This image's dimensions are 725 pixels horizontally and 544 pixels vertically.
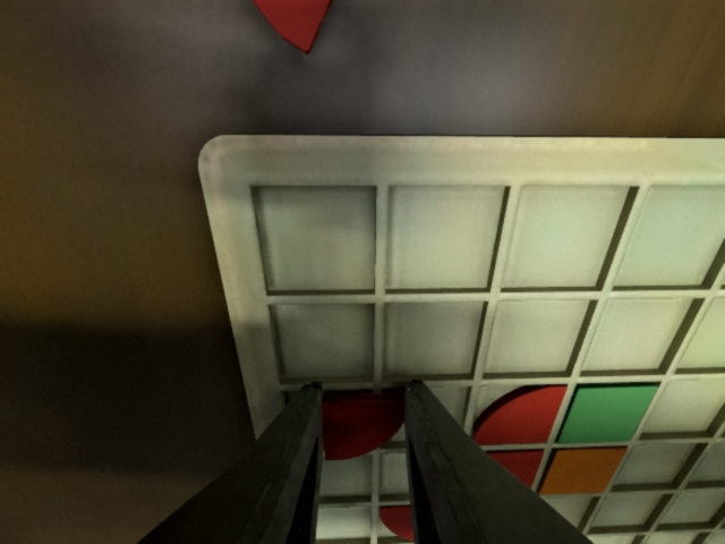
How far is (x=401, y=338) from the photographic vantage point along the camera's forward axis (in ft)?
0.302

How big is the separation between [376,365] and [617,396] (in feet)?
0.245

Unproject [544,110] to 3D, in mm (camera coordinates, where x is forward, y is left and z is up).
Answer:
(71, -39, 34)

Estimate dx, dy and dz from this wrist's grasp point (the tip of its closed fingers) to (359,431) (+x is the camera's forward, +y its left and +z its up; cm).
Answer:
(0.1, 0.1, -1.0)

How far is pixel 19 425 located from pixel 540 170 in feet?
0.539

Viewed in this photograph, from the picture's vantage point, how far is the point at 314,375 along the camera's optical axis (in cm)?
9.7

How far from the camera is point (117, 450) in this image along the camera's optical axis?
0.112 m

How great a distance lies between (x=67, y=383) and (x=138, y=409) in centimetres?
2.1

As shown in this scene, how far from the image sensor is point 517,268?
0.084m

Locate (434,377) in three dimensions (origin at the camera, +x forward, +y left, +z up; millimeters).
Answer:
(97, -21, -31)

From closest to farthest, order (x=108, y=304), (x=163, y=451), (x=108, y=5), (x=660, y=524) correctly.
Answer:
1. (x=108, y=5)
2. (x=108, y=304)
3. (x=163, y=451)
4. (x=660, y=524)

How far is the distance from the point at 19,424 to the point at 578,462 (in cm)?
18.2

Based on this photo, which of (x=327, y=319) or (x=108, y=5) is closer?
(x=108, y=5)

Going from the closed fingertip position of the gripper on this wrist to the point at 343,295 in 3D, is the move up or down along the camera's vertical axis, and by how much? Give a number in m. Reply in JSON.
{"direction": "up", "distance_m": 0.031}

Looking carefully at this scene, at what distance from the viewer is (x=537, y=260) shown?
0.273ft

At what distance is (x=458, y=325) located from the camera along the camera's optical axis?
0.091 metres

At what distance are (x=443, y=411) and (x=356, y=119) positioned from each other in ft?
0.217

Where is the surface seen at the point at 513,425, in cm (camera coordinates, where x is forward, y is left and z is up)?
(10.5, -4.7, -4.8)

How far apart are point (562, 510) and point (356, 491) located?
85mm

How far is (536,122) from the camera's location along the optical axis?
0.072 m

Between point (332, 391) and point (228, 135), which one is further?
point (332, 391)

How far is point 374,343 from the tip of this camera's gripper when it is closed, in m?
0.019

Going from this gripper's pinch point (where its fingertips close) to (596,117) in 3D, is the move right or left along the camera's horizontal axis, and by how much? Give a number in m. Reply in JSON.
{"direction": "right", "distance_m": 0.050}

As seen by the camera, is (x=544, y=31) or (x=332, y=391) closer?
(x=544, y=31)

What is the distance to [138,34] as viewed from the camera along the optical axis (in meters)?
0.062

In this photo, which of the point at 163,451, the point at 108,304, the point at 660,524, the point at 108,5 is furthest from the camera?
the point at 660,524

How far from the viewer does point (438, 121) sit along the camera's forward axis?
7.1 cm
